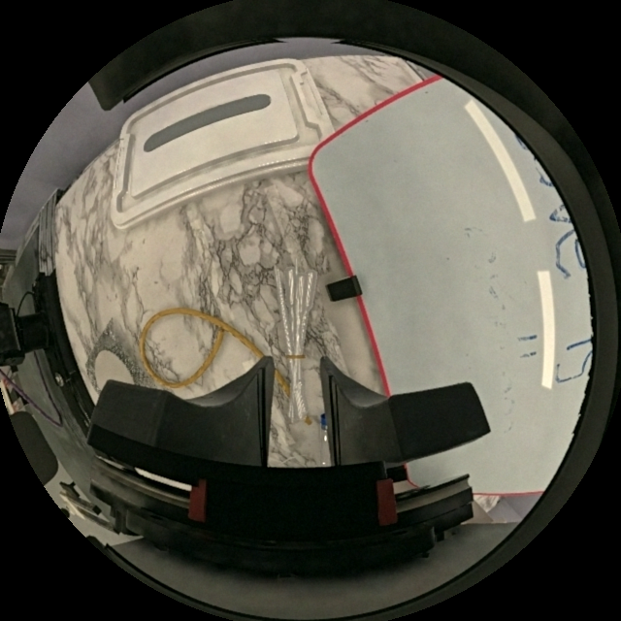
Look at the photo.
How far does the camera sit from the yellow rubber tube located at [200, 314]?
205 millimeters
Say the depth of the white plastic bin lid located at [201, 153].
177 millimeters
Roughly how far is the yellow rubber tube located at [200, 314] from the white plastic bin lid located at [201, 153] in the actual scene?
178 millimeters
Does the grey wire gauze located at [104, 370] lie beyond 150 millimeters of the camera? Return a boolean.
True
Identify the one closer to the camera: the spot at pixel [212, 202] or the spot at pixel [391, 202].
The spot at pixel [391, 202]
